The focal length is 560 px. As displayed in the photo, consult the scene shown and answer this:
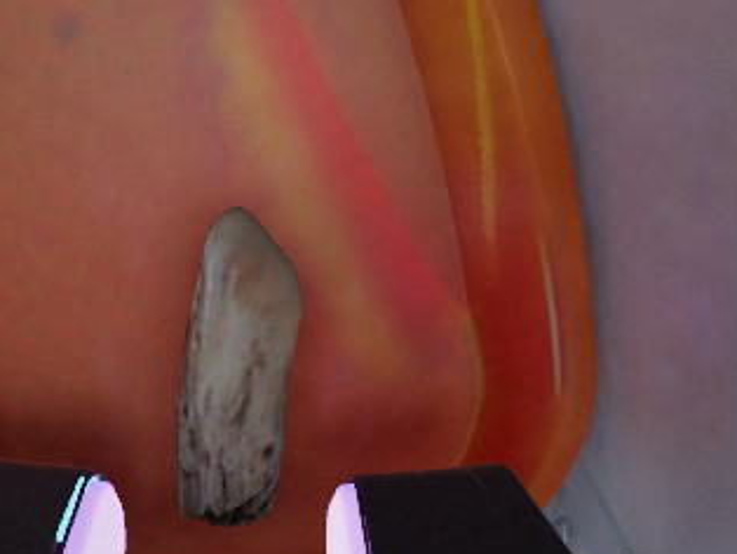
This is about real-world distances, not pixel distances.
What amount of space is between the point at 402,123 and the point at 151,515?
10.4cm

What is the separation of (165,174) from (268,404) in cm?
4.7

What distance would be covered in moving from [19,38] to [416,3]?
7.2cm

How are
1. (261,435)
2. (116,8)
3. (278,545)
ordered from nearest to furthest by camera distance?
(116,8) → (261,435) → (278,545)

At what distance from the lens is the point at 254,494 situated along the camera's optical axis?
0.109 metres

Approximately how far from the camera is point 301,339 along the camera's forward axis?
11.0 cm

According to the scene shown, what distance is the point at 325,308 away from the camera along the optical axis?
0.109 m

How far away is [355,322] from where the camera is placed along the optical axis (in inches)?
4.36

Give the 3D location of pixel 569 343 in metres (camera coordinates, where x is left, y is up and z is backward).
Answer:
(-0.040, -0.013, -0.107)

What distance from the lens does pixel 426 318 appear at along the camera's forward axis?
0.373 ft

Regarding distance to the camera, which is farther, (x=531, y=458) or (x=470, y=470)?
(x=531, y=458)

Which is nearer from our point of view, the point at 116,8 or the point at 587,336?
the point at 116,8

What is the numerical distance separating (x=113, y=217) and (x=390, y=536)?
7.2 centimetres

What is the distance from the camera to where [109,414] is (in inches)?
4.21

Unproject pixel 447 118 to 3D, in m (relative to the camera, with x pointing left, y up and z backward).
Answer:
(-0.015, 0.029, -0.099)

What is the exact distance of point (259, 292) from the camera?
0.316 feet

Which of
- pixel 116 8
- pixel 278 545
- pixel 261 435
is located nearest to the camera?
pixel 116 8

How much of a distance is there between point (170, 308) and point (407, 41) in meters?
0.067

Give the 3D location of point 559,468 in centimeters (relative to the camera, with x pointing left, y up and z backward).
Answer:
(-4.5, -4.3, -11.8)

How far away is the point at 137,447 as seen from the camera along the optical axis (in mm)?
111

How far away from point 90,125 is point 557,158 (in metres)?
0.083

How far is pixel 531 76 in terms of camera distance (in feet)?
0.290
